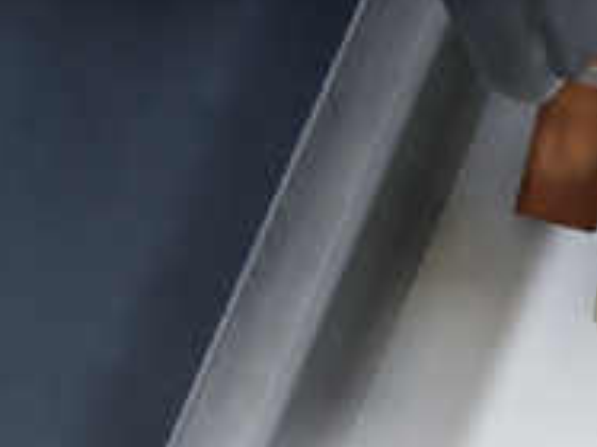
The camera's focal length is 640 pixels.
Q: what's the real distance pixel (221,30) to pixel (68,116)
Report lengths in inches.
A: 7.9 inches
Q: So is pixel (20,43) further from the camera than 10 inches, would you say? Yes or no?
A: yes
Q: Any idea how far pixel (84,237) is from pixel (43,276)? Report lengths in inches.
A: 2.4 inches
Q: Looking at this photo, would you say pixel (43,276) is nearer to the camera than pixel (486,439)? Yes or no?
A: no
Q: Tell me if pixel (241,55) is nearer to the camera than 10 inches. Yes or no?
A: no
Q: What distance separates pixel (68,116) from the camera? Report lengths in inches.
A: 33.1 inches
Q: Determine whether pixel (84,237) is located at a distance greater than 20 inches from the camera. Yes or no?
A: yes
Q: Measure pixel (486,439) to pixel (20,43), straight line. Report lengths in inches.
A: 32.3 inches
